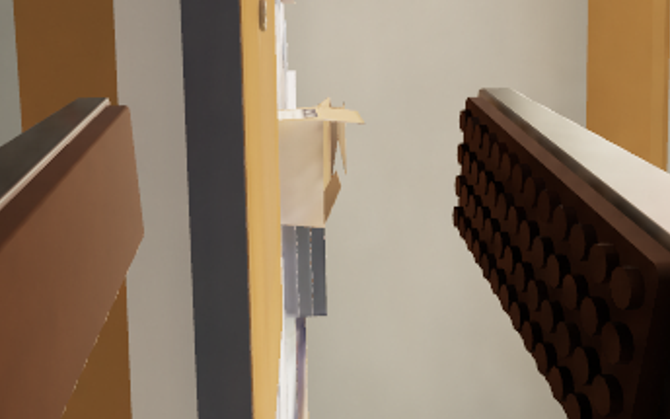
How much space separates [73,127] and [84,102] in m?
0.01

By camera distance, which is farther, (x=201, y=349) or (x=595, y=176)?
(x=201, y=349)

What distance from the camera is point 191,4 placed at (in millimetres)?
125

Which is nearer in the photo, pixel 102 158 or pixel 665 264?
pixel 665 264

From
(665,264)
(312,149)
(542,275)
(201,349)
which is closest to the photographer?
(665,264)

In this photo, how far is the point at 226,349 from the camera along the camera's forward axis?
133mm

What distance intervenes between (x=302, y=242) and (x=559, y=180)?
66.7 cm

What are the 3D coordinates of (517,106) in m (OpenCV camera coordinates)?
(0.023, -0.013, 0.087)

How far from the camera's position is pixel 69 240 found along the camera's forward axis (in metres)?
0.07

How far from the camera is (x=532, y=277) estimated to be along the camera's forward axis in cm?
7.1

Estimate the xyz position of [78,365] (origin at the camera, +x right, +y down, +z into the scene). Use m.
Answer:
(-0.026, 0.016, 0.068)

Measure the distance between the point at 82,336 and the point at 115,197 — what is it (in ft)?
0.07

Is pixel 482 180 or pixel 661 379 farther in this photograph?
pixel 482 180

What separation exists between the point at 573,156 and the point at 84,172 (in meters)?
0.05

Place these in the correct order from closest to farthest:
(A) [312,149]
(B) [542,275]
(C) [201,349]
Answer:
(B) [542,275]
(C) [201,349]
(A) [312,149]

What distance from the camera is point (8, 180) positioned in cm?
6.2

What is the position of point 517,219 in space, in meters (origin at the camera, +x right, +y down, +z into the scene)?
(0.019, 0.001, 0.073)

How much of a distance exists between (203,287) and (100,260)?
0.06 meters

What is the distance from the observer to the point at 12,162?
0.07 metres

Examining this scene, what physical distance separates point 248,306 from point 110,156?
0.06 metres

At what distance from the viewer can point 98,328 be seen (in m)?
0.07

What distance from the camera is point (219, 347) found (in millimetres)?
133

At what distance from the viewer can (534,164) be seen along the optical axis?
70 millimetres
